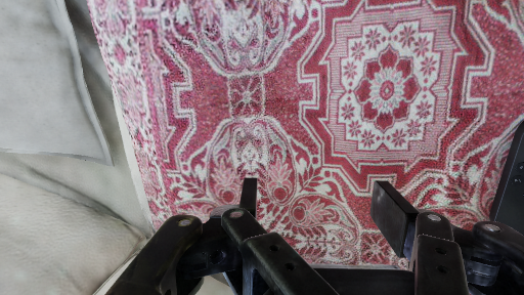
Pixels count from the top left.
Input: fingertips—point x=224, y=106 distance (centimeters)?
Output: 14.5 centimeters
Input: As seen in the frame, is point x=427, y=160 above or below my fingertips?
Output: Above
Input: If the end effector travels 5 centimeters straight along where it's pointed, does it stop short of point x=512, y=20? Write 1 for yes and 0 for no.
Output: 1
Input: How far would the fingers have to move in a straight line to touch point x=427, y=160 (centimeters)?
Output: 15.7 centimeters
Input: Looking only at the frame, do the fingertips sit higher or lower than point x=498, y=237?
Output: Higher
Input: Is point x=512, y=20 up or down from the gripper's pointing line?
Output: Up
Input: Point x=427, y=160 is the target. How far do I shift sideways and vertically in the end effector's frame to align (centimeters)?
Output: 12.0 centimeters to the right, then 1.7 centimeters down
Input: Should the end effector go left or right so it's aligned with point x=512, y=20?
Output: Right
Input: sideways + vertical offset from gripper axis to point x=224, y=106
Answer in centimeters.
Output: 6.2 centimeters to the left, then 2.7 centimeters up
